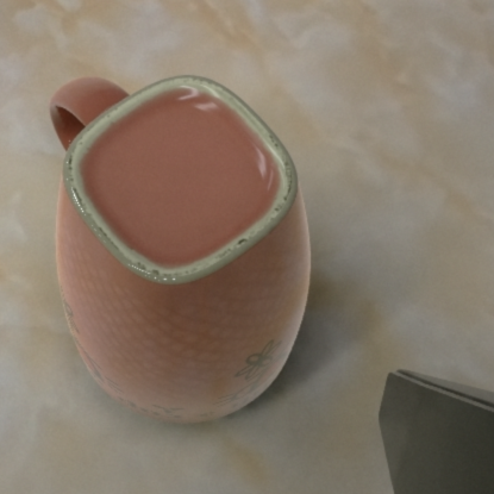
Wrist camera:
So is point (x=335, y=13) left of the fingers, or right of them? Tell me briefly.
Answer: Aligning the TCP with point (x=335, y=13) requires a shift to the right.
Is point (x=476, y=55) leftward or rightward of the gripper? Tell me briefly.
Answer: The lateral correction needed for point (x=476, y=55) is to the right.
How far in the gripper's pointing direction does point (x=476, y=55) lie beyond the fingertips? Tell me briefly.
Answer: Looking down the gripper's axis, the fingertips are behind point (x=476, y=55) by 7.1 inches.
If the gripper moves 5.1 inches in the direction it points, is it still short of point (x=335, y=13), or not? Reply YES or NO.
Answer: YES
